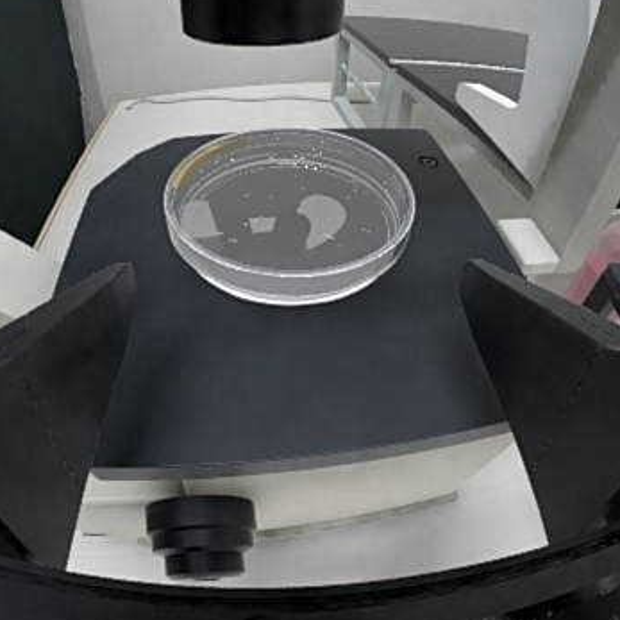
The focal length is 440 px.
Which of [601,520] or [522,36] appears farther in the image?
[522,36]

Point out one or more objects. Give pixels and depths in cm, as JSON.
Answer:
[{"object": "petri dish lid", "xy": [270, 206], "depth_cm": 14.7}]

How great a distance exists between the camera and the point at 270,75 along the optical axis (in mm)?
631

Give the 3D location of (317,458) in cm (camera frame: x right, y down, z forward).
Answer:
(0.2, 4.0, 11.4)

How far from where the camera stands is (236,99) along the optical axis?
58.2cm

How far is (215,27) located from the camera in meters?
0.088

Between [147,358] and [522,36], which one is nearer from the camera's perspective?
[147,358]

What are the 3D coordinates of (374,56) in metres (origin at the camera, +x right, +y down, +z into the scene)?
(0.073, -0.272, 0.413)

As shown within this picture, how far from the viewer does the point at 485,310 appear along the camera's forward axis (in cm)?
10.1

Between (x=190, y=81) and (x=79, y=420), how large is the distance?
66.9cm

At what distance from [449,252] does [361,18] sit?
1.598 feet

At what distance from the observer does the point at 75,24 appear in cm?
46.8

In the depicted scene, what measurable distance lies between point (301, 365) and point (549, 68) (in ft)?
0.676

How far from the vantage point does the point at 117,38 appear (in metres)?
0.517

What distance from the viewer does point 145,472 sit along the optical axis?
109 millimetres

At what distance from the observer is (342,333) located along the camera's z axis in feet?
0.453

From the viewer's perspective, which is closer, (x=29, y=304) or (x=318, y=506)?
(x=29, y=304)

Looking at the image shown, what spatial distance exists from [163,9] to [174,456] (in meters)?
0.641
